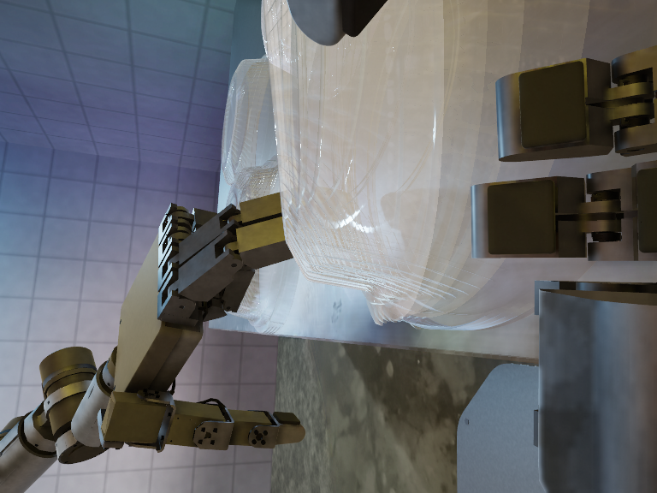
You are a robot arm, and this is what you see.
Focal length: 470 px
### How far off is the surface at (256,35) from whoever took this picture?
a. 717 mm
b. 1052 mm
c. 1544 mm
b

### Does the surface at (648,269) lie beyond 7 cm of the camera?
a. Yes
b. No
a

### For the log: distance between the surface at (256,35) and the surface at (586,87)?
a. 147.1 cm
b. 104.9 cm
b

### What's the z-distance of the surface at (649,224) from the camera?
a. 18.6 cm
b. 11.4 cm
b

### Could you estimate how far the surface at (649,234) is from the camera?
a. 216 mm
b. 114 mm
b

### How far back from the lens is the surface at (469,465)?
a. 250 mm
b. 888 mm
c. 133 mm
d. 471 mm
b

